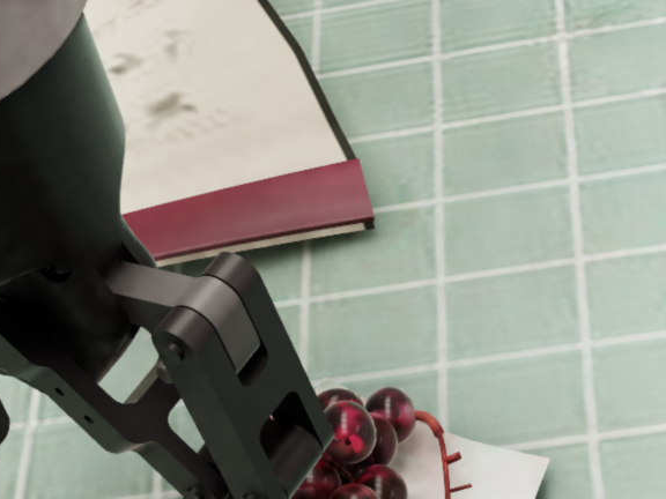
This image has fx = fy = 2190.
Question: Of pixel column 433, row 411 and pixel column 24, row 335, which sits deeper in the scene?
Answer: pixel column 433, row 411

Question: Pixel column 605, row 423 — depth?
Answer: 68.4 cm

Question: Is pixel column 153, row 151 at a shallower depth than pixel column 533, row 471? (Y/N)
Answer: N

Question: Pixel column 34, row 444 is how far from the camera?
Answer: 73.8 cm

Question: If I'm looking through this camera, how far away is pixel column 361, row 231?
Answer: 77.0 cm

Question: Between pixel column 34, row 444 and pixel column 24, row 335, what's the distance?
Answer: 26.5 cm

